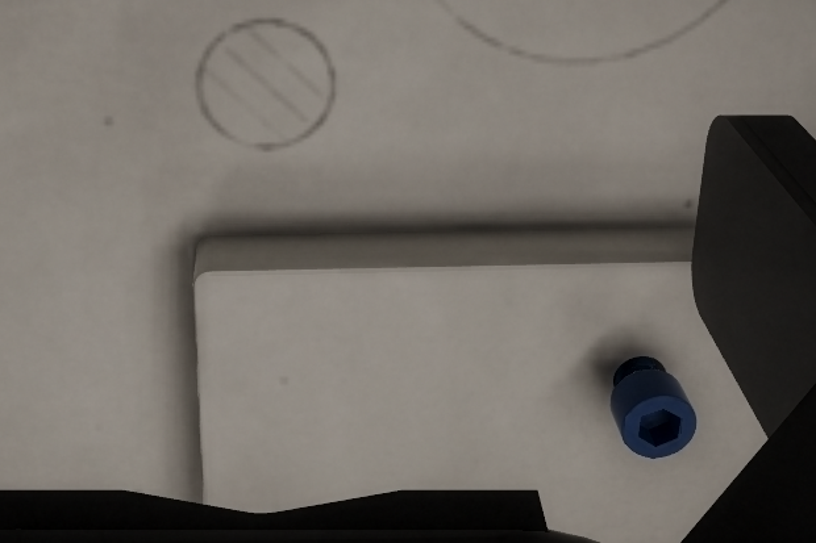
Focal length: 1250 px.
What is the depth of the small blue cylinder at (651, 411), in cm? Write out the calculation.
True size ~ 1.7 cm
Edges: (626, 361), (672, 453)
Size in pixels = sqrt((672 - 626)**2 + (453 - 361)**2) = 103 px
Depth = focal length * true size / size in pixels = 1250 * 1.7 / 103 = 20.6 cm
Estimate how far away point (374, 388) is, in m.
0.21
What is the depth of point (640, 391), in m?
0.20
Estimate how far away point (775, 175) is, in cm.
10.8
